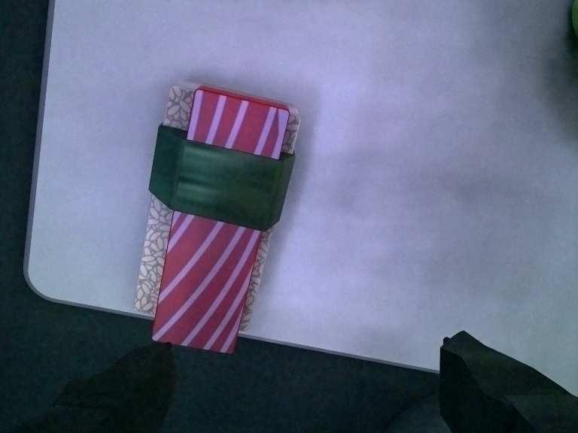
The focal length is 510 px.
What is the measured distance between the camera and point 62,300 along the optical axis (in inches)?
7.17

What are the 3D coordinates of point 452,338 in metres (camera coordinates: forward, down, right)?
(0.106, 0.025, 0.034)

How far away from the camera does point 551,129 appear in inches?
6.68

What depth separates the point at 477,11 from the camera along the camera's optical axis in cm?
15.6

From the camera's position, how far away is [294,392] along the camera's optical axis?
210mm

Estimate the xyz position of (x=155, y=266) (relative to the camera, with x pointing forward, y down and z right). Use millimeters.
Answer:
(156, 15, -40)

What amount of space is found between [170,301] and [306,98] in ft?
0.245

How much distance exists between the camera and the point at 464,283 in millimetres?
187

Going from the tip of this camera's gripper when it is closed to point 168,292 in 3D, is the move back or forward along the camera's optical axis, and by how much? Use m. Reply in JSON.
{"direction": "forward", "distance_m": 0.034}

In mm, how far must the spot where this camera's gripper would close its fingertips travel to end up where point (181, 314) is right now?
50

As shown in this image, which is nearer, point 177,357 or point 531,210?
point 531,210

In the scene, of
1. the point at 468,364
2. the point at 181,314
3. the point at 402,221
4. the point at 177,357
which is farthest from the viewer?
the point at 177,357

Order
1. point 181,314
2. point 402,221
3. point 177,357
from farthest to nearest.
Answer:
point 177,357
point 402,221
point 181,314

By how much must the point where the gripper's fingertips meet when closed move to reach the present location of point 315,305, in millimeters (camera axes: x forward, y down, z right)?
(75, 4, 7)

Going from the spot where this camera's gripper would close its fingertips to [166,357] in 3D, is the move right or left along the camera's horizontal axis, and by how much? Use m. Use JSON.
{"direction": "left", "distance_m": 0.028}

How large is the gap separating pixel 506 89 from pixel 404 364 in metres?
0.107

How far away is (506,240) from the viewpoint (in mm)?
182

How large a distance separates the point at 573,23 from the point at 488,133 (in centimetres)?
4.0

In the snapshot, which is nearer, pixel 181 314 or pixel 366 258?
pixel 181 314

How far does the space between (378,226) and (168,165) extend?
77 millimetres

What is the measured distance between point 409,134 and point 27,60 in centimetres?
12.4

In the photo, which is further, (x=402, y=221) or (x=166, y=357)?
(x=402, y=221)

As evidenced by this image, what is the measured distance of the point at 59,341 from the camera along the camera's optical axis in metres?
0.197

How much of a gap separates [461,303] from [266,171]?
0.099m

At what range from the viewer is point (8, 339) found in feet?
0.641

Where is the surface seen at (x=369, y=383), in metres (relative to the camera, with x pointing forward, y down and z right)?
(0.210, 0.068, 0.033)

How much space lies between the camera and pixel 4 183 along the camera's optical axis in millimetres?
175
